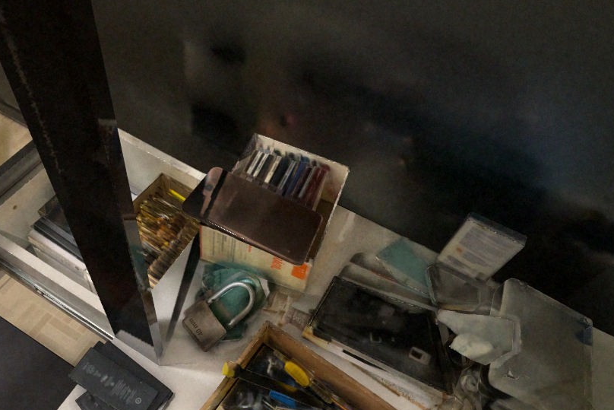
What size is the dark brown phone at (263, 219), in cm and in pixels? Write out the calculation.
True span ≈ 15.1 cm
Edge pixels: (194, 188), (312, 242)
Span in the image = √((312 - 194)² + (242 - 188)²) = 130 px
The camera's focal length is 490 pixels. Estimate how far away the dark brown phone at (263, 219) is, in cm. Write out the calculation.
Distance = focal length × true span / span in the image = 490 × 15.1 / 130 = 56.9 cm
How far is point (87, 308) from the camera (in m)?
0.672
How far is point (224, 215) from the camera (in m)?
0.551
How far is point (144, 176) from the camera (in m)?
0.871
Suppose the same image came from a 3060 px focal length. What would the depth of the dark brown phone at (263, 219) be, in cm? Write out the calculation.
Distance = focal length × true span / span in the image = 3060 × 15.1 / 130 = 355.4 cm
